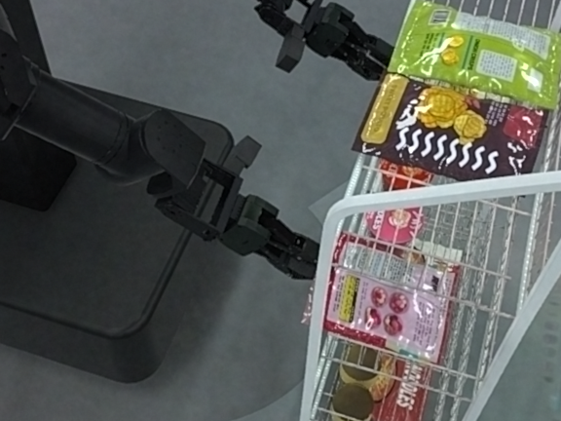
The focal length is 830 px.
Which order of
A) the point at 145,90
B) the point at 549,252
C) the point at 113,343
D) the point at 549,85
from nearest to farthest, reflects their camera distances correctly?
the point at 549,85 → the point at 113,343 → the point at 549,252 → the point at 145,90

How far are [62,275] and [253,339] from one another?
1.595 feet

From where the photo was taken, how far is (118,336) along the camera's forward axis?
1589 mm

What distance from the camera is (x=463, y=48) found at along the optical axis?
118.4 centimetres

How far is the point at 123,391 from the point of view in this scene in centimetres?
184.6

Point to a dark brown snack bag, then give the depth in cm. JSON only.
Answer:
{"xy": [400, 107], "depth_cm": 114.7}

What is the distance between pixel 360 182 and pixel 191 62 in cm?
64.1

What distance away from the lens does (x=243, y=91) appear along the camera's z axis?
2.371 m

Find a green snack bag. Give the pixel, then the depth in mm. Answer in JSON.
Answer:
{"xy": [449, 40], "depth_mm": 1195}

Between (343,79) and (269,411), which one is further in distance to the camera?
(343,79)

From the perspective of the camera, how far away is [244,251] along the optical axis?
121.8cm

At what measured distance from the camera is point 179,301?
1783mm

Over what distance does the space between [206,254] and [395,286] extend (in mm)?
733

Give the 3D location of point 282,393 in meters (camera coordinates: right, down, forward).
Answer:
(0.006, 0.406, 1.850)

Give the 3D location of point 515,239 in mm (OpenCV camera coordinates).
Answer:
(601, 74, 2098)

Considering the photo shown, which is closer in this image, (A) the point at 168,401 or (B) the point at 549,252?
(A) the point at 168,401

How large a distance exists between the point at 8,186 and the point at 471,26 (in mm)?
995

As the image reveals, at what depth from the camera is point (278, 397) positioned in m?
1.844

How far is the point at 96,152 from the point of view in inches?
42.10
